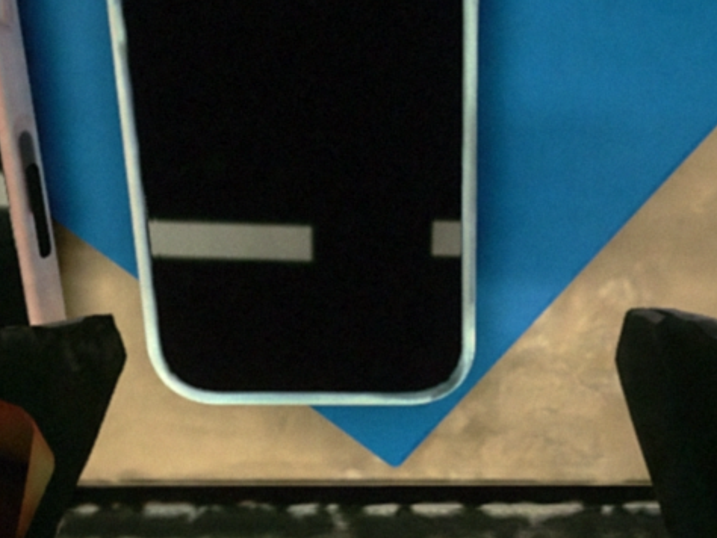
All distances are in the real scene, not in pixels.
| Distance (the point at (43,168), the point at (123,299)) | 37 millimeters. |
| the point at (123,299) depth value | 193 millimeters. |
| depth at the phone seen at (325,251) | 167 millimeters. |
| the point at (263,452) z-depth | 203 millimeters. |
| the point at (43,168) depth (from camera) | 183 millimeters. |
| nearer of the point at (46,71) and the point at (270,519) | The point at (46,71). |
